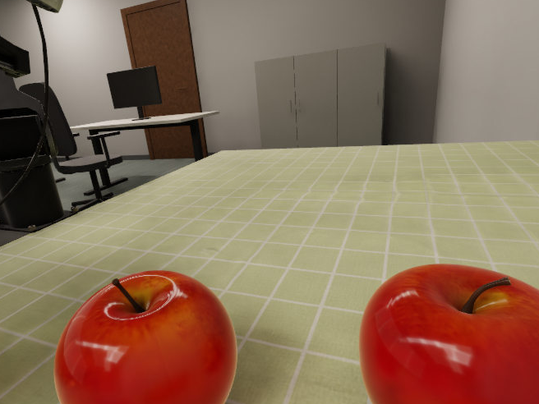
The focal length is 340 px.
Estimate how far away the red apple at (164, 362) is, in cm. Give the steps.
Physical size ≈ 7.3 cm
Endpoints: (54, 362), (236, 362)
Apparent size = 236 − 54 = 182 px
Distance = focal length × physical size / apparent size = 340 × 7.3 / 182 = 13.6 cm
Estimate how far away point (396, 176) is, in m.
0.531
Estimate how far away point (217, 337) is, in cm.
14.1
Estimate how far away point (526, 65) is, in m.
1.066
